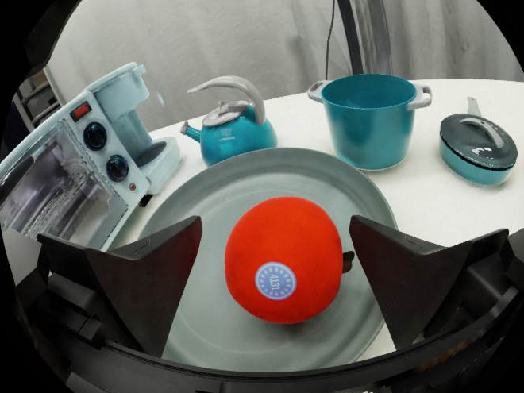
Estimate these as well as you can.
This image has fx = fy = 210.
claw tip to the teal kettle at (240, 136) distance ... 0.177 m
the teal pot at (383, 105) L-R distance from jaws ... right 0.158 m
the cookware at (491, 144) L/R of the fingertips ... right
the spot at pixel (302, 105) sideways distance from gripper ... right 0.068 m
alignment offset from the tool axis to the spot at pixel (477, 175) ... right 0.212 m, up 0.013 m
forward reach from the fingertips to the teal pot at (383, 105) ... 0.176 m
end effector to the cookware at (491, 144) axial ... 0.041 m
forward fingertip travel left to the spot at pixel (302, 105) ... 0.336 m
